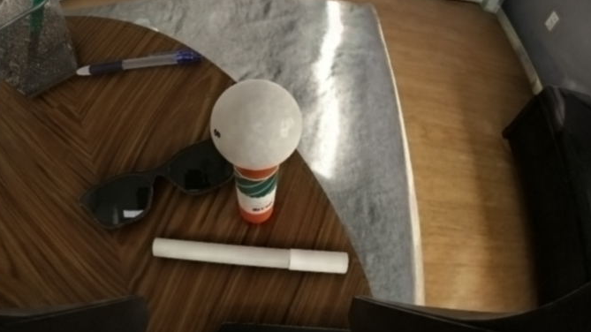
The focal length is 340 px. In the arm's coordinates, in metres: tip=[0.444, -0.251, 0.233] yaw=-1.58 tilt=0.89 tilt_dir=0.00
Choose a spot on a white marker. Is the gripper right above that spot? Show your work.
White marker: at (235, 254)
Going straight down, the gripper lands at: (252, 312)
Offset right in the image ≈ -0.011 m
Offset up in the image ≈ 0.041 m
Image right, in the arm's axes = (cos(yaw), sin(yaw)) = (cos(-1.58), sin(-1.58)) = (-0.009, -1.000)
Image up, in the arm's axes = (-sin(yaw), cos(yaw)) = (1.000, -0.009)
Move = offset right · image right + offset up · image up = -0.011 · (-0.009, -1.000) + 0.041 · (1.000, -0.009) = (0.041, 0.011) m
New position = tip + move = (0.444, -0.251) + (0.041, 0.011) = (0.485, -0.240) m
Length of the move = √(0.041² + 0.011²) = 0.042 m
Lined up (within 0.02 m)? 0.042 ≥ 0.02, so no
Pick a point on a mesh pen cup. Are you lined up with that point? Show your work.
Mesh pen cup: at (49, 82)
Going straight down, the gripper lands at: (252, 312)
Offset right in the image ≈ -0.232 m
Offset up in the image ≈ 0.231 m
Image right, in the arm's axes = (cos(yaw), sin(yaw)) = (cos(-1.58), sin(-1.58)) = (-0.009, -1.000)
Image up, in the arm's axes = (-sin(yaw), cos(yaw)) = (1.000, -0.009)
Move = offset right · image right + offset up · image up = -0.232 · (-0.009, -1.000) + 0.231 · (1.000, -0.009) = (0.233, 0.230) m
New position = tip + move = (0.444, -0.251) + (0.233, 0.230) = (0.677, -0.021) m
Length of the move = √(0.233² + 0.230²) = 0.327 m
Lined up (within 0.02 m)? 0.327 ≥ 0.02, so no
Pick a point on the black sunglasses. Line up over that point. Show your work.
Black sunglasses: at (200, 177)
Going straight down, the gripper lands at: (252, 312)
Offset right in the image ≈ -0.041 m
Offset up in the image ≈ 0.103 m
Image right, in the arm's axes = (cos(yaw), sin(yaw)) = (cos(-1.58), sin(-1.58)) = (-0.009, -1.000)
Image up, in the arm's axes = (-sin(yaw), cos(yaw)) = (1.000, -0.009)
Move = offset right · image right + offset up · image up = -0.041 · (-0.009, -1.000) + 0.103 · (1.000, -0.009) = (0.103, 0.040) m
New position = tip + move = (0.444, -0.251) + (0.103, 0.040) = (0.547, -0.211) m
Length of the move = √(0.103² + 0.040²) = 0.110 m
Lined up to begin with (within 0.02 m)? 0.110 ≥ 0.02, so no
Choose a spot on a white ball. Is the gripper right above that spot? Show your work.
White ball: at (248, 134)
Going straight down, the gripper lands at: (252, 312)
Offset right in the image ≈ 0.000 m
Offset up in the image ≈ 0.067 m
Image right, in the arm's axes = (cos(yaw), sin(yaw)) = (cos(-1.58), sin(-1.58)) = (-0.009, -1.000)
Image up, in the arm's axes = (-sin(yaw), cos(yaw)) = (1.000, -0.009)
Move = offset right · image right + offset up · image up = 0.000 · (-0.009, -1.000) + 0.067 · (1.000, -0.009) = (0.067, -0.001) m
New position = tip + move = (0.444, -0.251) + (0.067, -0.001) = (0.511, -0.252) m
Length of the move = √(0.067² + (-0.001)²) = 0.067 m
Lined up (within 0.02 m)? 0.067 ≥ 0.02, so no
